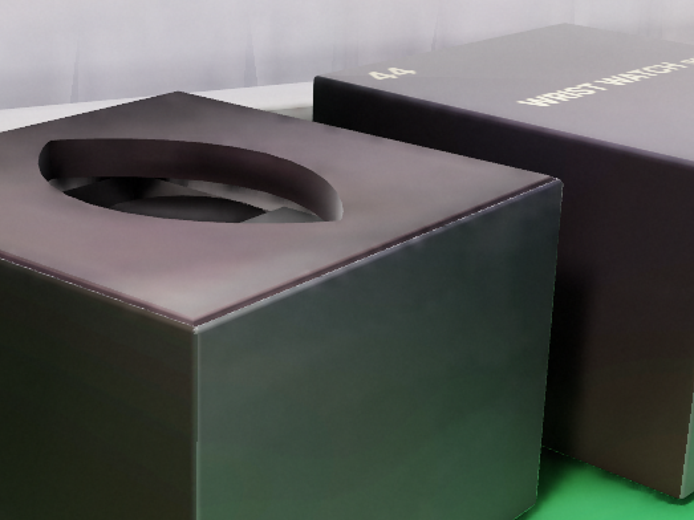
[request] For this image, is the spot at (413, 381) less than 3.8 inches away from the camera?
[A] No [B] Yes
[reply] A
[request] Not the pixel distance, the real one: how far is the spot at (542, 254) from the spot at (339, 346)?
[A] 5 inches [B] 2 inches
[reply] B
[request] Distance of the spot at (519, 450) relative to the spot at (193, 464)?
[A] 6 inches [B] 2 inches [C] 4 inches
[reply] C
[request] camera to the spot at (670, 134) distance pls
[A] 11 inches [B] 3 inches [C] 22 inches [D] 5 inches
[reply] A
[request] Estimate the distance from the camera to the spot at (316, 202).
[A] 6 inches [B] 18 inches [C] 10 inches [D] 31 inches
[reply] C
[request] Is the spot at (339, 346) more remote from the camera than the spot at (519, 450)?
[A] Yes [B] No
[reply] B
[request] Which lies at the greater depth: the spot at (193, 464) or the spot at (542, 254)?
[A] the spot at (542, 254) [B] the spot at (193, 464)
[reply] A
